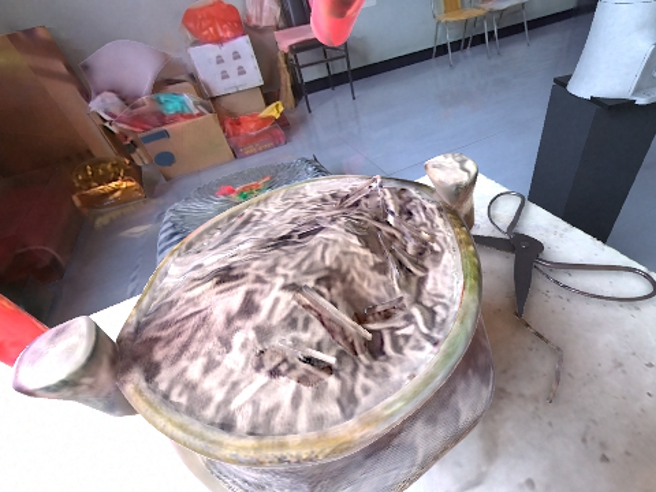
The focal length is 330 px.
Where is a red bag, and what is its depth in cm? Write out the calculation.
Location: (241, 129)
Endpoints: (225, 127), (274, 120)
Span in the image = √((274 − 225)² + (127 − 120)²) = 49 px
Physical span ≈ 29.9 cm
Distance from the camera = focal length × physical span ÷ span in the image = 330 × 29.9 ÷ 49 = 201.4 cm
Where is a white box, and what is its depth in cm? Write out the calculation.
Location: (231, 56)
Endpoints: (195, 72), (255, 57)
Span in the image = √((255 − 195)² + (72 − 57)²) = 62 px
Physical span ≈ 35.3 cm
Distance from the camera = focal length × physical span ÷ span in the image = 330 × 35.3 ÷ 62 = 187.9 cm
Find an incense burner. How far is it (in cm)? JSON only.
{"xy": [321, 280], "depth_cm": 14.0}
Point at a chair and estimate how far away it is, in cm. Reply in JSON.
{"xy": [305, 43], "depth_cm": 208.2}
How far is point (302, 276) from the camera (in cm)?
14.0
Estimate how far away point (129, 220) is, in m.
1.558
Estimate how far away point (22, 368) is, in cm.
11.8
